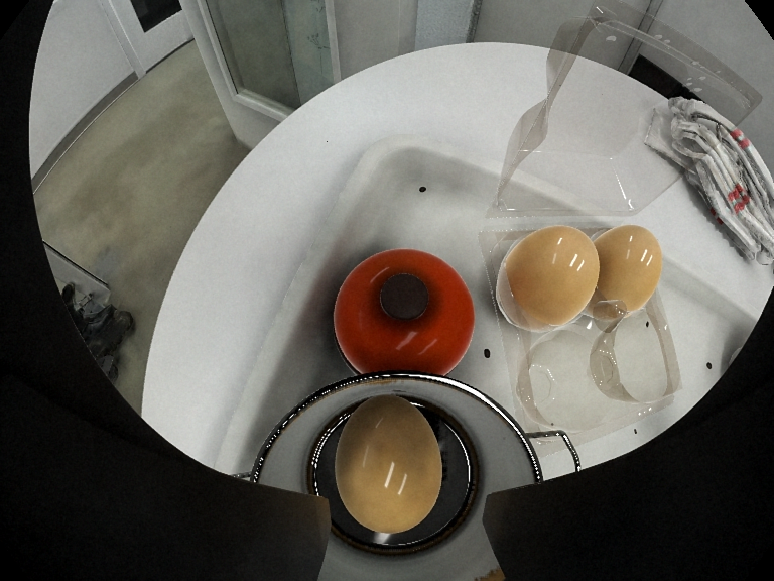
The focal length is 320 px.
State the distance between the gripper fingertips and the small orange dome. Roughly is fine. Write numbers in words.
Answer: seven centimetres
what's the side-to-side gap from the fingers to the spot at (x=515, y=112)
Roughly is fine. Write numbers in words.
Answer: right: eleven centimetres
remaining TCP advance to the egg seen at (x=389, y=437)? Roughly is fine. Write numbers in words.
Answer: three centimetres
